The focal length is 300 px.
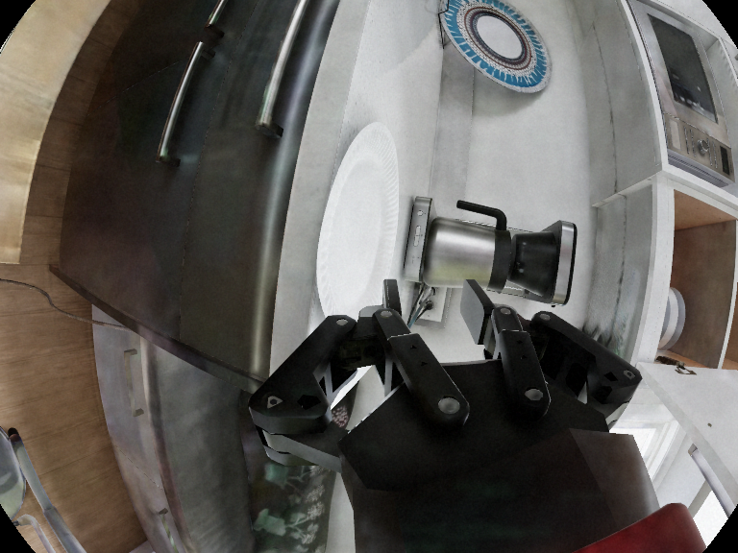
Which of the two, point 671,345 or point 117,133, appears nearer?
point 117,133

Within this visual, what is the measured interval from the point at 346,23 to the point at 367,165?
0.501 ft

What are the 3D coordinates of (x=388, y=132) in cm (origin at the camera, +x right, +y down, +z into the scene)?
(2.0, -14.9, 28.5)

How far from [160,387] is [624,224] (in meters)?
1.104

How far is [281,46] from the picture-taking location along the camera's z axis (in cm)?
22.2

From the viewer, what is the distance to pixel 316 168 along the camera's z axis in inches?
8.90

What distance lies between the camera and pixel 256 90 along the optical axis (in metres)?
0.268

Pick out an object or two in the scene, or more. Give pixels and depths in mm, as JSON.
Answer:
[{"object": "white paper plate", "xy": [345, 267], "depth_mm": 278}, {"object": "kitchen cabinet", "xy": [156, 140], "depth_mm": 320}, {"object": "steel coffee carafe", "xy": [450, 244], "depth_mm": 564}, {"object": "silver microwave", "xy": [677, 145], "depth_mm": 328}, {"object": "coffee filter basket", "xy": [540, 252], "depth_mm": 524}, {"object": "blue patterned round platter", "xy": [516, 44], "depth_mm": 673}]

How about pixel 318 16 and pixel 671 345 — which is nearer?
pixel 318 16

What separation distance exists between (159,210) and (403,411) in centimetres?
38.4

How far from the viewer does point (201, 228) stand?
0.947 ft

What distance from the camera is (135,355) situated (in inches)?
20.76

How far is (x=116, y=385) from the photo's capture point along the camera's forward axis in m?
0.575

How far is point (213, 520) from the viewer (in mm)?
599

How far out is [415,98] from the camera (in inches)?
18.45

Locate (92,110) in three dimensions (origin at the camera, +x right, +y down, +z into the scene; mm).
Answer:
(-676, -405, 423)

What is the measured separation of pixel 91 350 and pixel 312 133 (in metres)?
1.043

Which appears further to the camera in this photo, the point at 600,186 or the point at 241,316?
the point at 600,186
